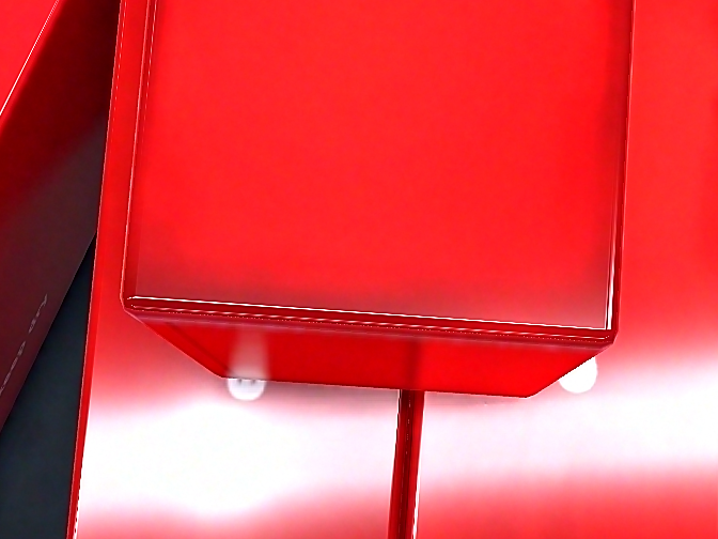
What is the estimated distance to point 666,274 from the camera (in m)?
0.179

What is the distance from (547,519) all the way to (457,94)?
0.245 ft

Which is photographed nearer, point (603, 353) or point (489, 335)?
point (489, 335)

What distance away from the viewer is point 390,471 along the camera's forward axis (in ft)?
0.576

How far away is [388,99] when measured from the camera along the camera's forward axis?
0.117m

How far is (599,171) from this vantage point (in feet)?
0.379

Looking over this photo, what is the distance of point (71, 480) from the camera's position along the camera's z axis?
24.0cm

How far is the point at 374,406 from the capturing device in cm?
17.7

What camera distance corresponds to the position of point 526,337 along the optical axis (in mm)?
114

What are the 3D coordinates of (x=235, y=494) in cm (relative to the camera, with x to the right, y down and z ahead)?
(-1.5, 2.8, 17.5)

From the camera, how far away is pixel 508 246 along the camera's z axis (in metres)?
0.115

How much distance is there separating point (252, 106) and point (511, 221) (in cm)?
2.3

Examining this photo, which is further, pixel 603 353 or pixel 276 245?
pixel 603 353

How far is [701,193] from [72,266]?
10.9 cm

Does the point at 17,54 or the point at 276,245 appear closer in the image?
the point at 276,245

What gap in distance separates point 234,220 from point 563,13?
3.2cm

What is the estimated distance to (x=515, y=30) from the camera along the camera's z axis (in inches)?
4.62

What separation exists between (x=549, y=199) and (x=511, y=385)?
0.152 feet

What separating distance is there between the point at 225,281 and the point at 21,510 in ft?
0.454

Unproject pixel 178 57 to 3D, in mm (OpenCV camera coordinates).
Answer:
(-14, -17, 118)

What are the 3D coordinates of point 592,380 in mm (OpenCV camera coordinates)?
(29, 14, 177)
